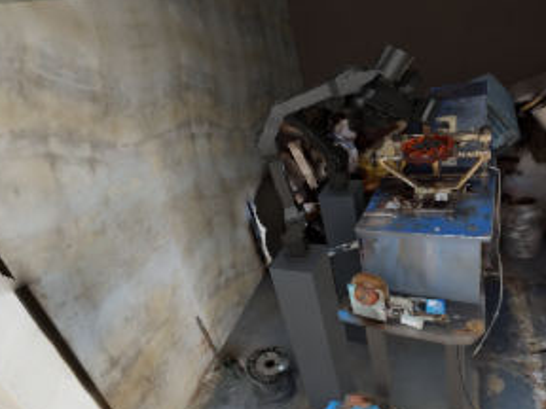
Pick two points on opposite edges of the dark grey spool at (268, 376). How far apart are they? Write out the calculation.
Actual size: about 15.8 cm
Opposite edges: (252, 382), (287, 370)
Apparent size = sqrt((287 - 252)^2 + (382 - 370)^2) = 37 px
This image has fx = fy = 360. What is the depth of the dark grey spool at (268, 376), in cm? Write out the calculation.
Depth = focal length * actual size / apparent size = 360 * 15.8 / 37 = 153.7 cm
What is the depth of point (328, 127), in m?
2.368
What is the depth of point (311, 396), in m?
1.368
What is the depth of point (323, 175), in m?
2.028
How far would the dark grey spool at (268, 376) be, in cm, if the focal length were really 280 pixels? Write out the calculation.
Depth = focal length * actual size / apparent size = 280 * 15.8 / 37 = 119.6 cm
